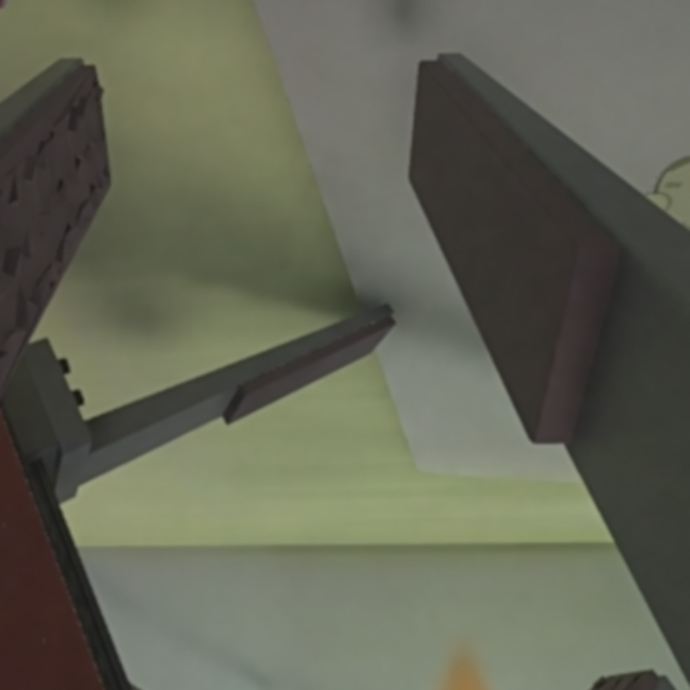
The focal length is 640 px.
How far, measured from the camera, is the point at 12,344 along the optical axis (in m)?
0.058

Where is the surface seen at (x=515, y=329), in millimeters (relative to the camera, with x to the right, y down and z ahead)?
(14, -3, 60)

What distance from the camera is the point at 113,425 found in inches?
5.63

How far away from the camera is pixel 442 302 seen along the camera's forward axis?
0.190 metres

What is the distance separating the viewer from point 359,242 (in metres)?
0.168

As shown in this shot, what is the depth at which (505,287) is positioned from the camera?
6.1 centimetres

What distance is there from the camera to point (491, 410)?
0.820ft

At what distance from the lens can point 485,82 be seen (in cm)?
7.6

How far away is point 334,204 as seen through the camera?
0.155 metres

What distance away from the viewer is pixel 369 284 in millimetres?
185

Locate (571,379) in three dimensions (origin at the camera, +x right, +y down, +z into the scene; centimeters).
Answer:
(1.7, 0.1, 5.4)
